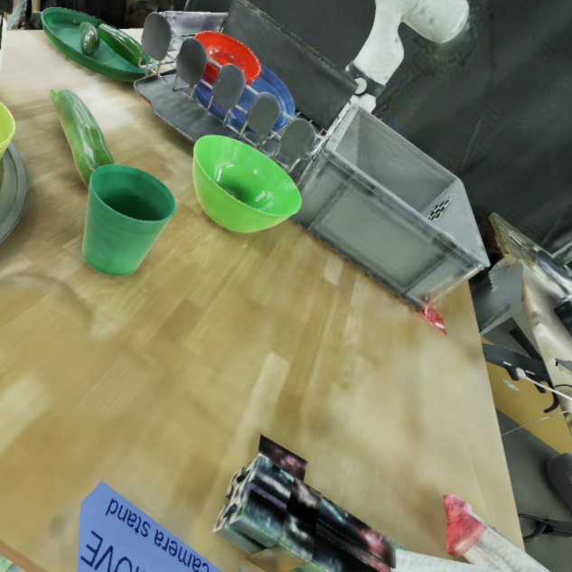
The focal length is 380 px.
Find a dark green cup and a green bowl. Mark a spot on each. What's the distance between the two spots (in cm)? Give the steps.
Dark green cup: at (117, 221), depth ≈ 31.1 cm
Green bowl: at (261, 206), depth ≈ 56.2 cm
Difference in the image plane ≈ 14.3 cm
Depth difference = 56.2 − 31.1 = 25.1 cm
Distance = √(difference in the image plane² + depth difference²) = √(14.3² + 25.1²) = 28.9 cm
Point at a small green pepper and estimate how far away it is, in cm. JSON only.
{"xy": [88, 42], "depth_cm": 61.2}
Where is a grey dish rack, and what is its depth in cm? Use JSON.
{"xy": [156, 30], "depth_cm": 53.0}
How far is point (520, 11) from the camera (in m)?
1.149
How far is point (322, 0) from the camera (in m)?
1.300
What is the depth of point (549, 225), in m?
1.479
